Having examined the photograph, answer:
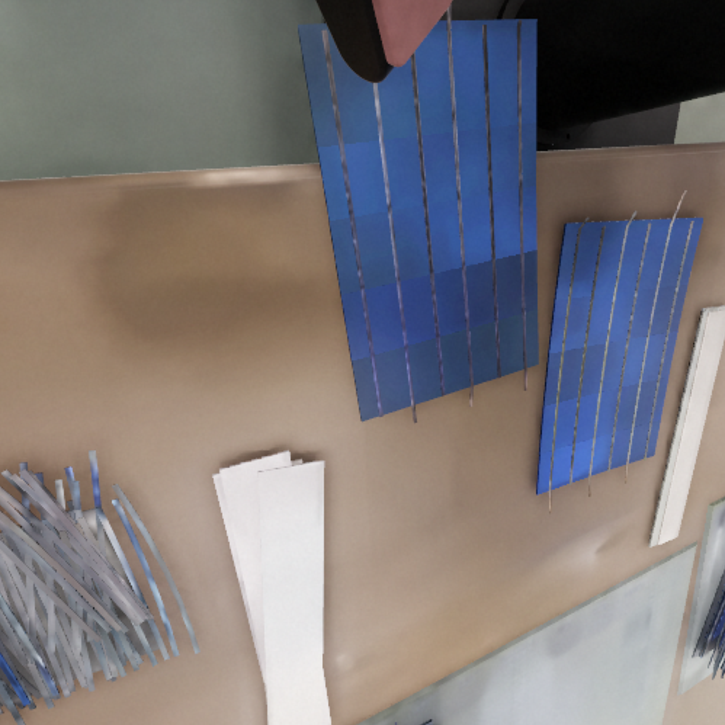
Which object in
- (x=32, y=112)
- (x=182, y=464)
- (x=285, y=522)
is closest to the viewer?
(x=182, y=464)

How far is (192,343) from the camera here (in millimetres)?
172

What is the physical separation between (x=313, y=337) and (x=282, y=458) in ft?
0.179

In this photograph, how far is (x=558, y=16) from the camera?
18.97 inches

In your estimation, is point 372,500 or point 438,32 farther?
point 372,500

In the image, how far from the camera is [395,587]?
0.252 metres

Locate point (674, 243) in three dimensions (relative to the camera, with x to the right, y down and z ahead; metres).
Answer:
(0.180, -0.068, 0.258)

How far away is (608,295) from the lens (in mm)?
251

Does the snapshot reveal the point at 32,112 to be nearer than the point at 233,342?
No

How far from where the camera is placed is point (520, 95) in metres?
0.196

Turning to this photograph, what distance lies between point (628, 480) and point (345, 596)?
0.694 feet

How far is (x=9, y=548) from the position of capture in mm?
161

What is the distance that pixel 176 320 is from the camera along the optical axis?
6.61 inches

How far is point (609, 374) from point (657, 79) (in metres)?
0.352

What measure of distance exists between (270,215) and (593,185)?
0.166 metres

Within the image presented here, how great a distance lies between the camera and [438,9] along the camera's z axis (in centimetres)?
10.1

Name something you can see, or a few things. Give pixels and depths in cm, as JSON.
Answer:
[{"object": "white strip", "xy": [246, 497], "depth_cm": 19.4}, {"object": "short ribbon", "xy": [196, 648], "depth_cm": 20.3}, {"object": "blue solar cell sheet", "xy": [439, 147], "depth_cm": 18.8}]

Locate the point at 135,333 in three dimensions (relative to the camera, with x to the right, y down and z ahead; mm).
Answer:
(-83, -11, 164)
